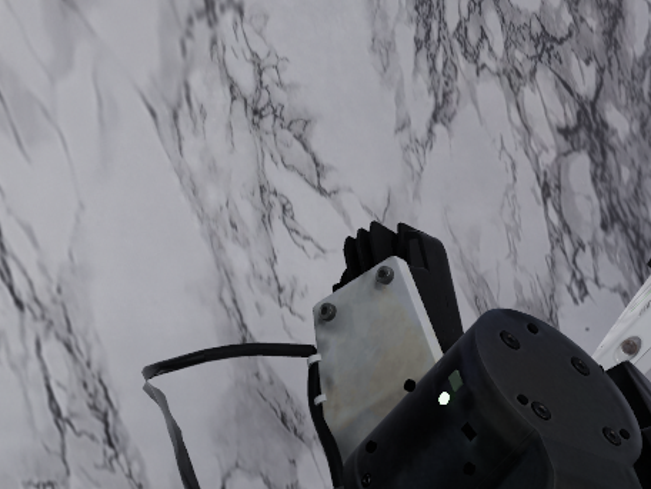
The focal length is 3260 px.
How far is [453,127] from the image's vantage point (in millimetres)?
1272

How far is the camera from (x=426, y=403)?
861mm

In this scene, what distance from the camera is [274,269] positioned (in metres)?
1.18

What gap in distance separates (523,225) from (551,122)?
0.06 metres

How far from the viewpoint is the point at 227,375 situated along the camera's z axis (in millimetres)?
1145

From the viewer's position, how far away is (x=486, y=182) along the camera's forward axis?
1.27 m

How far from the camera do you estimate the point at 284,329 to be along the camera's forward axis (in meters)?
1.17

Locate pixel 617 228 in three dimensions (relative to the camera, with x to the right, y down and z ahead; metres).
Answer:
(0.118, -0.007, 1.320)

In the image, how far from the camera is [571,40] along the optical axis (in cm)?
134.0

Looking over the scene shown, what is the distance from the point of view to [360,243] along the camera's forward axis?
1016 mm

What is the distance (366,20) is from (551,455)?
1.465ft

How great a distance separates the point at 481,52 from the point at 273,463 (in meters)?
0.23

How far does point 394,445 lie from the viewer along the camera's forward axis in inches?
34.06

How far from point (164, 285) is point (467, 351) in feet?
0.98

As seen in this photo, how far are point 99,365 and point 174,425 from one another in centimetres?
22.4

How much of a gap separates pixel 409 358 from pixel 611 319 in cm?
33.2

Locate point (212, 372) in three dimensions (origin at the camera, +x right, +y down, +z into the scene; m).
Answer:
(-0.040, 0.045, 1.141)

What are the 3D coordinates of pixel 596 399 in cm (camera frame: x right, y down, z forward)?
(7.2, 4.1, 87.4)
